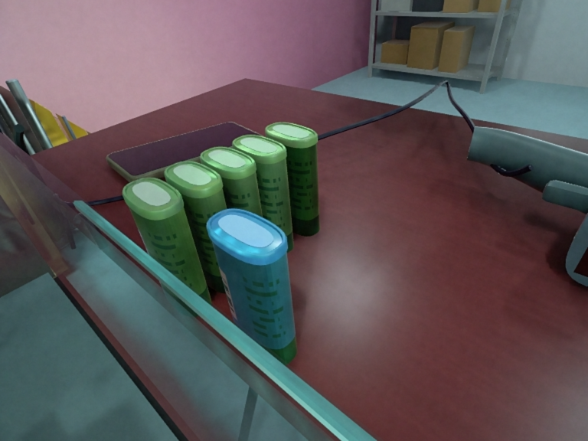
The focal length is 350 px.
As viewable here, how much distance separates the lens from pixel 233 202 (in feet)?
0.665

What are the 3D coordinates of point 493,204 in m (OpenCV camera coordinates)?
(0.160, -0.013, 0.280)

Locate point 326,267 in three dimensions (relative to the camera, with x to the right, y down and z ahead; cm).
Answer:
(2.2, 3.2, 23.5)

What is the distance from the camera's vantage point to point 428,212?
0.908ft

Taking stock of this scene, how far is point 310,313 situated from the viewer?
20.5cm

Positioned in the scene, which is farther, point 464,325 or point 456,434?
point 464,325

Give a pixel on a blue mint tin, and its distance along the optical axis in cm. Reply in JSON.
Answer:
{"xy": [239, 249], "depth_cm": 13.7}

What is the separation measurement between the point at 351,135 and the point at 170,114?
275 millimetres

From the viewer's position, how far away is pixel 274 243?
0.457 ft

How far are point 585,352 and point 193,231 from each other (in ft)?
0.700

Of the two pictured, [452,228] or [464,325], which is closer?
[464,325]

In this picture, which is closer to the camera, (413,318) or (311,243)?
(413,318)

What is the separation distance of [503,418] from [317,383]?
0.082 meters

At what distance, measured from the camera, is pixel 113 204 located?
319 millimetres

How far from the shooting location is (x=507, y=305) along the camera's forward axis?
0.200 meters

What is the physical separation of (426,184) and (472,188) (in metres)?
0.038

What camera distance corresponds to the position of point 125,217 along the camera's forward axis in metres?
0.300

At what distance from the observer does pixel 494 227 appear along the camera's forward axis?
0.256 metres
